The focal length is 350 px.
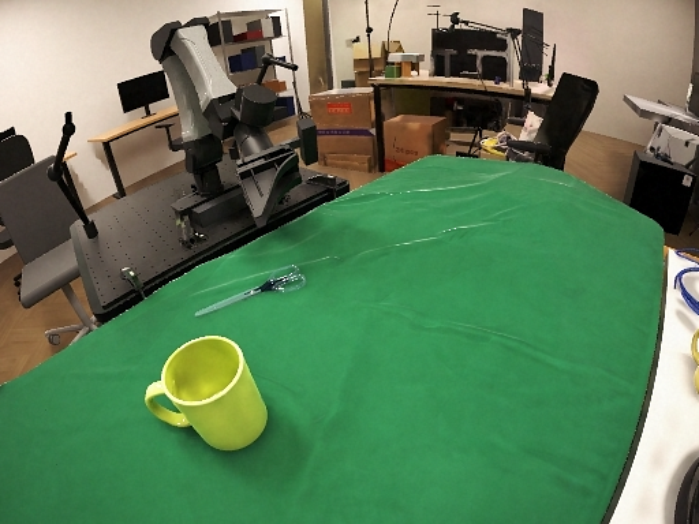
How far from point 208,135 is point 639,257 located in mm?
938

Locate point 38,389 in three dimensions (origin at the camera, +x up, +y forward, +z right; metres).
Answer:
(-0.201, 0.379, -0.489)

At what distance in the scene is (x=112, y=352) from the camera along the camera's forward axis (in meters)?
0.449

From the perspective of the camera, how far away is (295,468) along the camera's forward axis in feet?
0.987

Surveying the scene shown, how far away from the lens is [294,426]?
0.346 metres

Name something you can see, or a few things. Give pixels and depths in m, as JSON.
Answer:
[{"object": "scissors", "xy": [264, 287], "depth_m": 0.546}, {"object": "yellow green mug", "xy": [220, 371], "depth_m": 0.367}]

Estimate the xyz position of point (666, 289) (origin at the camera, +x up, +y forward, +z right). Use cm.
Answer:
(-5.2, 47.4, 59.5)

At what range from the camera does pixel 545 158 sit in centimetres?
139.0

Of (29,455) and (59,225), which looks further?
(59,225)

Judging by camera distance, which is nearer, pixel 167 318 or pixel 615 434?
pixel 615 434

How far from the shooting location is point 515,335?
0.423 meters

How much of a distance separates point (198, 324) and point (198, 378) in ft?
0.504

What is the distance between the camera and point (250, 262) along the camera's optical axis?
61.5 cm

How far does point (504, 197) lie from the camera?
713 millimetres

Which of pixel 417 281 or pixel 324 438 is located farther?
pixel 417 281

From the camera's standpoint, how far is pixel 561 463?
0.884ft

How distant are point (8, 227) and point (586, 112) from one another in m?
2.817

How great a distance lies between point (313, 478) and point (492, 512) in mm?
170
